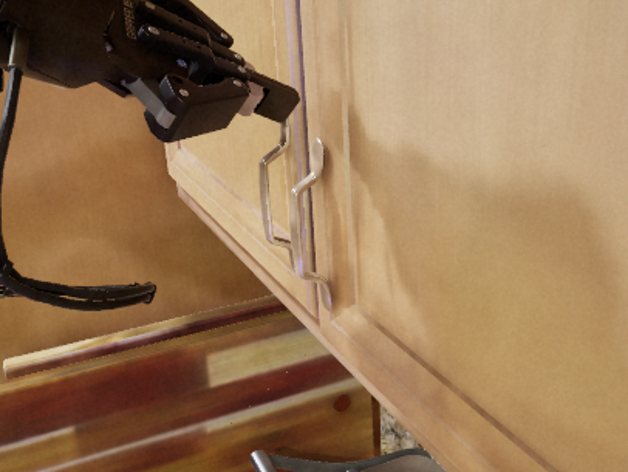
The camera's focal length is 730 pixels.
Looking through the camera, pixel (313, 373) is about 987 mm away.
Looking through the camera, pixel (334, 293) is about 519 mm away.
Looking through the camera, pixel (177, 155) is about 870 mm away.
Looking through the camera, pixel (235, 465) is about 985 mm away.
